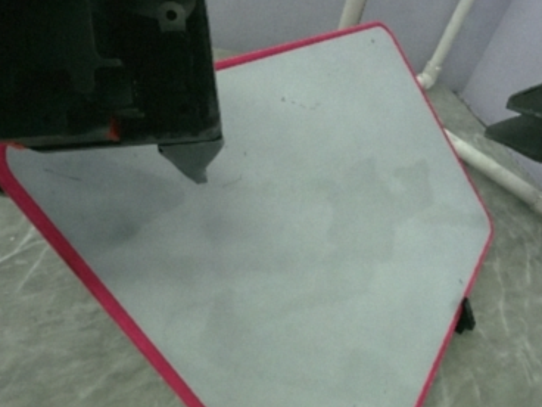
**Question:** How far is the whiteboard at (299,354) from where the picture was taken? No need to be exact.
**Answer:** approx. 22 cm

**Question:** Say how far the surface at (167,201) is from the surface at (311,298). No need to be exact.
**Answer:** approx. 11 cm

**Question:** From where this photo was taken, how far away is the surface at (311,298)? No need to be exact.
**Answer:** approx. 24 cm

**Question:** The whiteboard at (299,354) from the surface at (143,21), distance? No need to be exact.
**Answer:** approx. 19 cm

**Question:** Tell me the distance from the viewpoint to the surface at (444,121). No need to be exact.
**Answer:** approx. 71 cm

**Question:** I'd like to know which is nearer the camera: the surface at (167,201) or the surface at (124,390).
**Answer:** the surface at (167,201)

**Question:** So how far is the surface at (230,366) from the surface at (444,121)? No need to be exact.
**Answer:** approx. 68 cm

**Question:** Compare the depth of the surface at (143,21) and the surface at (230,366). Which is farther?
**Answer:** the surface at (230,366)

